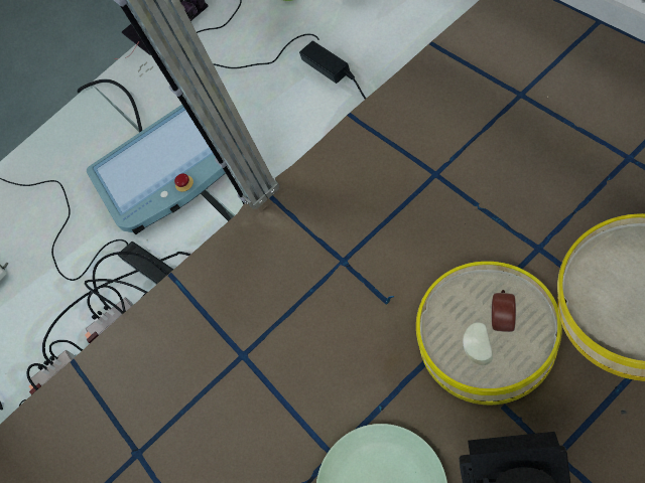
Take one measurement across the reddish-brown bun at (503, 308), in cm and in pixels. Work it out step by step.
True size: about 7.0 cm
Edge pixels: (503, 289), (503, 331)
Size in pixels = 331 - 289 = 42 px
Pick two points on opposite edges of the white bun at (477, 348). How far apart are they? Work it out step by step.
True size: about 6.4 cm
Edge pixels: (471, 324), (482, 365)
Size in pixels = sqrt((482 - 471)^2 + (365 - 324)^2) = 42 px
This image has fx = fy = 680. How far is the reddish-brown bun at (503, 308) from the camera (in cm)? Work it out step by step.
Depth = focal length * true size / size in pixels = 680 * 7.0 / 42 = 113.3 cm
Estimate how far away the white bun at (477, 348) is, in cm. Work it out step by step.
Depth = focal length * true size / size in pixels = 680 * 6.4 / 42 = 103.6 cm
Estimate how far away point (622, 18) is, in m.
0.259
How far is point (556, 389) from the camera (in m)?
1.048
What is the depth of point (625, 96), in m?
1.265
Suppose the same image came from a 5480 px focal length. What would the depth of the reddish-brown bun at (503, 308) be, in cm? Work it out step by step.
Depth = focal length * true size / size in pixels = 5480 * 7.0 / 42 = 913.3 cm
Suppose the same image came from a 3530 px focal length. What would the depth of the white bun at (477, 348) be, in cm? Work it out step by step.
Depth = focal length * true size / size in pixels = 3530 * 6.4 / 42 = 537.9 cm
